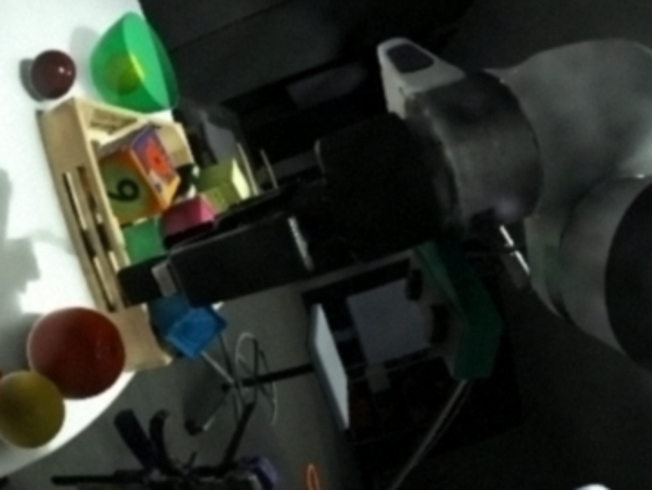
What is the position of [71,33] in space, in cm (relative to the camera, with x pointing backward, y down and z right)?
(-42.7, -28.0, -33.6)

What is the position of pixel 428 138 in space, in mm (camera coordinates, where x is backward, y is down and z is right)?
(-197, -52, 52)

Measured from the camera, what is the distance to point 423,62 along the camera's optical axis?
21.9 cm

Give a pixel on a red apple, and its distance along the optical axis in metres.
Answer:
(76, 349), 0.245 metres

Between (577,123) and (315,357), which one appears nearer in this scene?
(577,123)

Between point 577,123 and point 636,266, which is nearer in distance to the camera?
point 636,266

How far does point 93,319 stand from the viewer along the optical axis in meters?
0.267

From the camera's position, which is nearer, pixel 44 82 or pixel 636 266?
pixel 636 266

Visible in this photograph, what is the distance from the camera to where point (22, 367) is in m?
0.248

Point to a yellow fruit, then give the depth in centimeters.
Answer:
(29,424), 19.1 centimeters

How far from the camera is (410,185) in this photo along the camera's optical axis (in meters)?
0.191

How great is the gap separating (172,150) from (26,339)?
1.402ft

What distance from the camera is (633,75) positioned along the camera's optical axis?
175 mm

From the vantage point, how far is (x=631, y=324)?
13.9cm

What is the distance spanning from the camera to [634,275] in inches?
5.35

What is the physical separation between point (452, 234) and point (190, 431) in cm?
184.1

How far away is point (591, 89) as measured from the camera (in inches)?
6.96

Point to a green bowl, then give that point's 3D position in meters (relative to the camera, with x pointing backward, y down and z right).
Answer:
(143, 93), at (-0.448, -0.185, -0.221)

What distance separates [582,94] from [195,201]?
396mm

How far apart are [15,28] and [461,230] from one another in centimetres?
46.9
